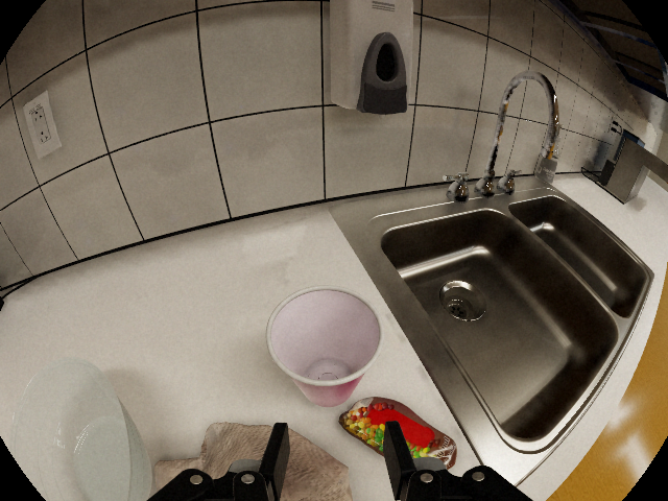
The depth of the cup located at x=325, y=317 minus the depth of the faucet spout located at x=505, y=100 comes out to -18.8 cm.
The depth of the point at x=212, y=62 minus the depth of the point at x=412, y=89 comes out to -13.7 cm.
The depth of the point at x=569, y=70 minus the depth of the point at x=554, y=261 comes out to 7.3 cm.
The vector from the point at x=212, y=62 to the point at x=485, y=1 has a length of 59.7 cm.
